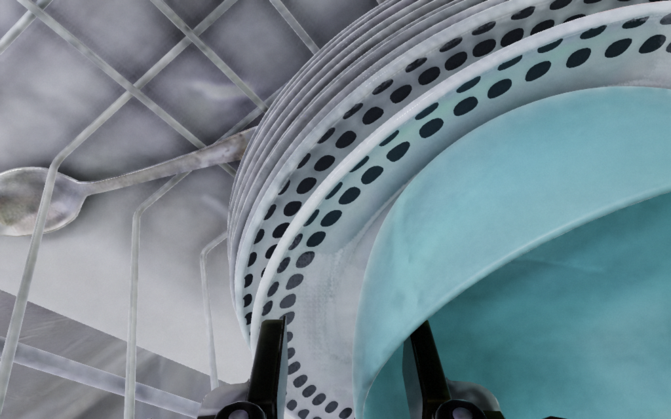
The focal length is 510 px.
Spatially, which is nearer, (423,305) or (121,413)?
(423,305)

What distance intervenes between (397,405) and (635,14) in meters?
0.158

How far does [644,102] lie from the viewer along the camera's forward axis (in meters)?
0.130

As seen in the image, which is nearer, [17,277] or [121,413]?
[17,277]

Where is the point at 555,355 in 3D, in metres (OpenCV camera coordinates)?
(0.104, 0.069, 0.242)

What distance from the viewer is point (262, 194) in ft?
0.621

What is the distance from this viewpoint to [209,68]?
0.741ft

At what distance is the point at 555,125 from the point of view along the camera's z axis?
0.434 feet

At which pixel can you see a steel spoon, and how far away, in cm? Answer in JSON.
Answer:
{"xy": [76, 192], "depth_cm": 24.1}

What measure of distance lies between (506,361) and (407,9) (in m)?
0.165

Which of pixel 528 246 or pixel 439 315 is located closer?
pixel 528 246

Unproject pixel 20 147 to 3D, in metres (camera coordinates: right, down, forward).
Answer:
(-0.140, -0.028, 0.228)

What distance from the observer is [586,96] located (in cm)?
14.4

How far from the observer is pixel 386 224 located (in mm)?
166

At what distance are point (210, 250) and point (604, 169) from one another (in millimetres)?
229

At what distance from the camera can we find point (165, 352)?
347 millimetres

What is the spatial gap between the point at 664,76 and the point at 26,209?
274mm

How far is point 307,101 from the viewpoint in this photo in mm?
186
